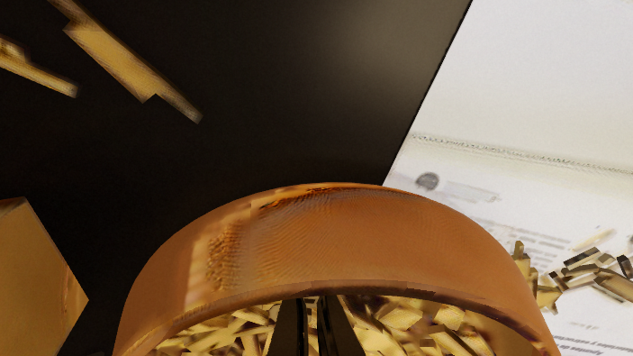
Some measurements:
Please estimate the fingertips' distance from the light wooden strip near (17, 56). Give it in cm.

about 12 centimeters

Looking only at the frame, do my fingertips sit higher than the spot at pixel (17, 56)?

no

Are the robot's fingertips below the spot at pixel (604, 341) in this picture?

no

